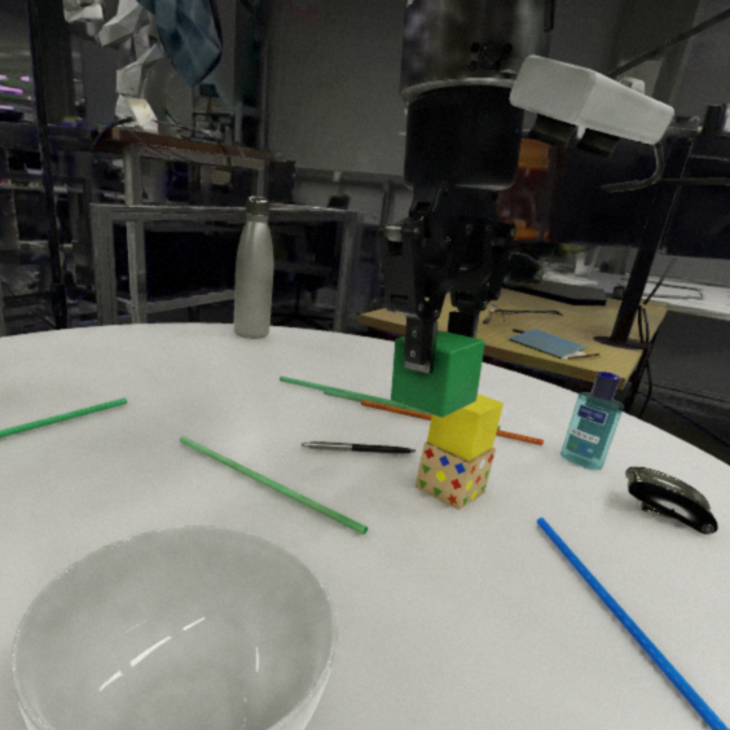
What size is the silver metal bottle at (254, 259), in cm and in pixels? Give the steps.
Real span ~ 22.1 cm
Opposite edges: (251, 338), (257, 215)
Span in pixels = sqrt((257 - 251)**2 + (338 - 215)**2) = 123 px
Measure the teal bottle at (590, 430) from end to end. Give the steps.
Real span ~ 8.5 cm
Opposite edges: (579, 465), (602, 398)
Span in pixels = sqrt((602 - 579)**2 + (465 - 398)**2) = 71 px
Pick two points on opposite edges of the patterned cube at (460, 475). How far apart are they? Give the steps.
Real span ~ 7.4 cm
Opposite edges: (419, 466), (487, 481)
Span in pixels = sqrt((487 - 419)**2 + (481 - 466)**2) = 70 px
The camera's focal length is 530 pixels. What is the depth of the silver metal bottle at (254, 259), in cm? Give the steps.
Depth = focal length * real span / span in pixels = 530 * 22.1 / 123 = 95.2 cm
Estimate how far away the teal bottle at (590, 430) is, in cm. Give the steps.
Depth = focal length * real span / span in pixels = 530 * 8.5 / 71 = 63.5 cm
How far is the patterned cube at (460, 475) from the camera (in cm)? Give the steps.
Depth = focal length * real span / span in pixels = 530 * 7.4 / 70 = 56.0 cm
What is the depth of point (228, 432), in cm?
64.1
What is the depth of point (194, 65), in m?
1.223
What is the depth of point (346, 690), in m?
0.329
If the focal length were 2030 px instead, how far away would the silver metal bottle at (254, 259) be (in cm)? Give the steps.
Depth = focal length * real span / span in pixels = 2030 * 22.1 / 123 = 364.7 cm
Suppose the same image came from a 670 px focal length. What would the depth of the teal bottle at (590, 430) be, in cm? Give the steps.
Depth = focal length * real span / span in pixels = 670 * 8.5 / 71 = 80.2 cm
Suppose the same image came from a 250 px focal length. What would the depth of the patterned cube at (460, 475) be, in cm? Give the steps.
Depth = focal length * real span / span in pixels = 250 * 7.4 / 70 = 26.4 cm
